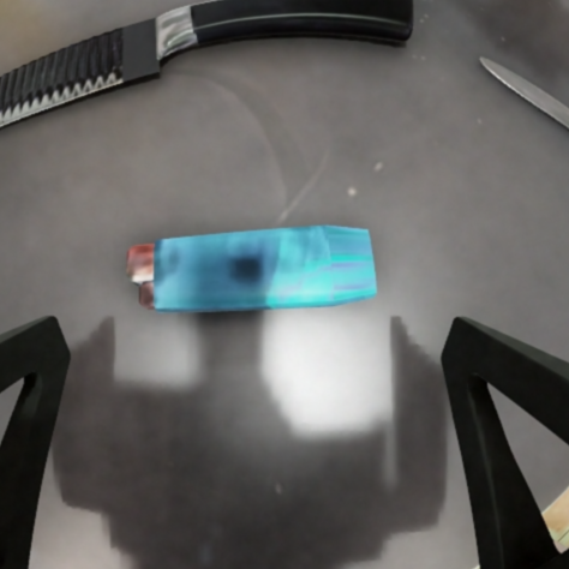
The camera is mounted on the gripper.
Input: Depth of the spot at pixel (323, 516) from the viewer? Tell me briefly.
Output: 118 mm.
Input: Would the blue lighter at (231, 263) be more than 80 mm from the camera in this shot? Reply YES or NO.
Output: YES
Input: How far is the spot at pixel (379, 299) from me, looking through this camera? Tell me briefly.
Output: 132 mm or so.
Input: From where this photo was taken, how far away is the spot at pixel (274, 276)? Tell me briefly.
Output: About 119 mm from the camera.
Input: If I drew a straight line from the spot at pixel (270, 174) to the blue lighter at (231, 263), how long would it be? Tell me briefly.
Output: ~42 mm
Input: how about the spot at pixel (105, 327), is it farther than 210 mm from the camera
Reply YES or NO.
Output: NO
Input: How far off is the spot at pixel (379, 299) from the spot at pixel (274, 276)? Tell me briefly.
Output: Just about 41 mm.
